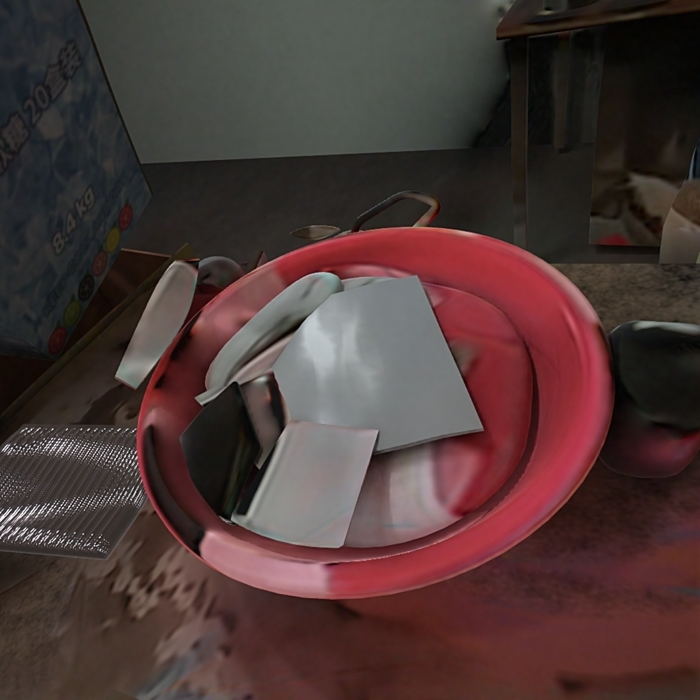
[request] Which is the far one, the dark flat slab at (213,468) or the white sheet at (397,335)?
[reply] white sheet
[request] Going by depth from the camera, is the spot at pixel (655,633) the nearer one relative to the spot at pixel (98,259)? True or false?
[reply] True.
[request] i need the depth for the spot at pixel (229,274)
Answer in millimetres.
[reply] 619
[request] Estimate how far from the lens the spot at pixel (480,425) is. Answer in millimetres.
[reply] 350
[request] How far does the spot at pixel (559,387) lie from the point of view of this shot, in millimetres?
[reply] 375
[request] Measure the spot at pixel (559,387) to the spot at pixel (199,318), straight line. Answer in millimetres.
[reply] 324
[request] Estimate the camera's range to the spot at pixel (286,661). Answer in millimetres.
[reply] 359
